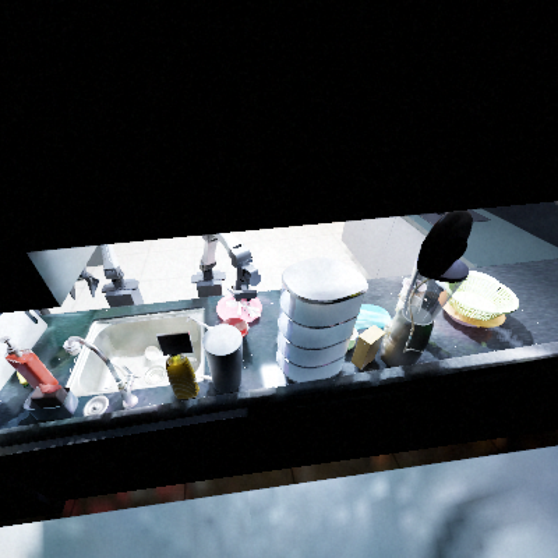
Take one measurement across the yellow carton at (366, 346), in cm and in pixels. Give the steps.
Physical span ≈ 17.4 cm
Endpoints: (358, 366), (375, 326)
Apparent span = sqrt((375 - 358)^2 + (366 - 326)^2) = 43 px
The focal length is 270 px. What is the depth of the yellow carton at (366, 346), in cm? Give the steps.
Distance from the camera = focal length * physical span / apparent span = 270 * 17.4 / 43 = 109.3 cm
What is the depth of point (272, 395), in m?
0.945
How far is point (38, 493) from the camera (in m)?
1.276
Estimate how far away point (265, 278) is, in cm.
292.6
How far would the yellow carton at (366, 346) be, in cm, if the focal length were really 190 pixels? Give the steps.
Distance from the camera = focal length * physical span / apparent span = 190 * 17.4 / 43 = 76.9 cm
